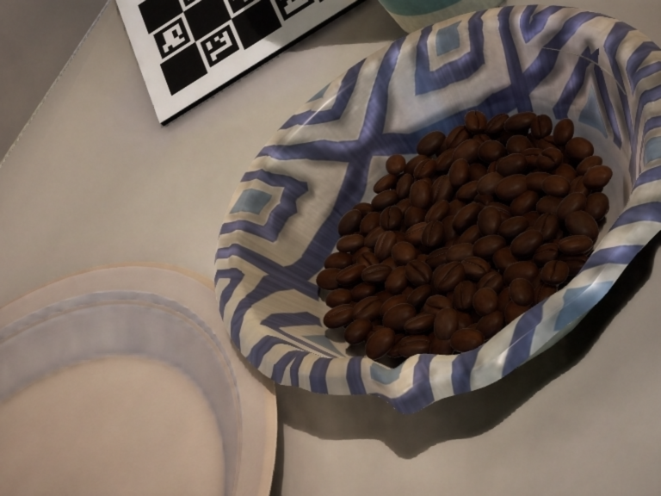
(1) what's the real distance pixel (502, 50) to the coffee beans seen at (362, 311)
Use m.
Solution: 0.098
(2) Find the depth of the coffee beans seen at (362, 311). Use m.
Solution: 0.324
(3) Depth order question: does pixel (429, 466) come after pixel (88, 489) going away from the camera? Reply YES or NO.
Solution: NO
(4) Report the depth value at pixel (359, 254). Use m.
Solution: 0.344
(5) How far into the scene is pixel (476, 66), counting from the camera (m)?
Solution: 0.355
